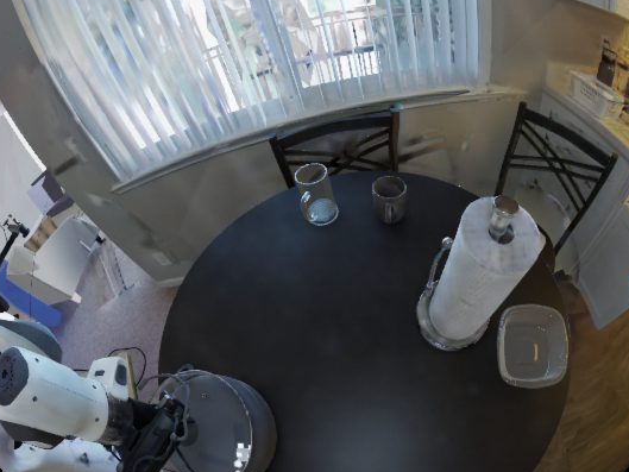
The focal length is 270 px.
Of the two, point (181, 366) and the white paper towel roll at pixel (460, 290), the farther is point (181, 366).
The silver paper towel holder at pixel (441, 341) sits 48.7 cm from the camera.
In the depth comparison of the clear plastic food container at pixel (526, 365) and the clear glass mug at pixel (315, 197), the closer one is the clear plastic food container.
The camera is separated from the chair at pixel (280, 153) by 93.5 cm.
